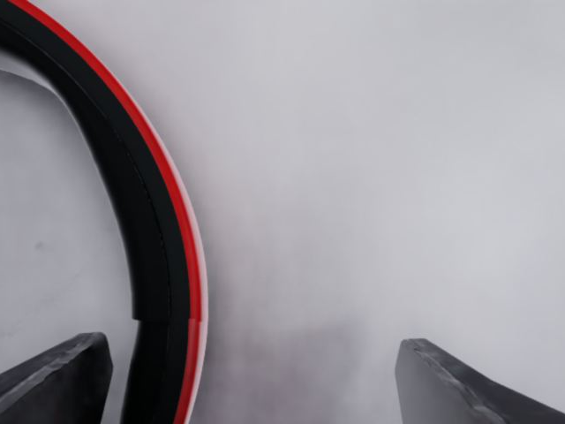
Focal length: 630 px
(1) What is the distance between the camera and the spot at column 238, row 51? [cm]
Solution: Depth: 17.1 centimeters.
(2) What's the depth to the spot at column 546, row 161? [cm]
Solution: It's about 16.8 centimeters away.
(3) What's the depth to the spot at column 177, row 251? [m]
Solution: It's 0.136 meters away.
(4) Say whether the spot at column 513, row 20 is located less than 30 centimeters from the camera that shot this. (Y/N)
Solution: Y
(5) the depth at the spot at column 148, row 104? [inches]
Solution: It's 6.8 inches away.
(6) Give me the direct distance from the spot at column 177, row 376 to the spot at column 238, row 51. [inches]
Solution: ~3.4 inches
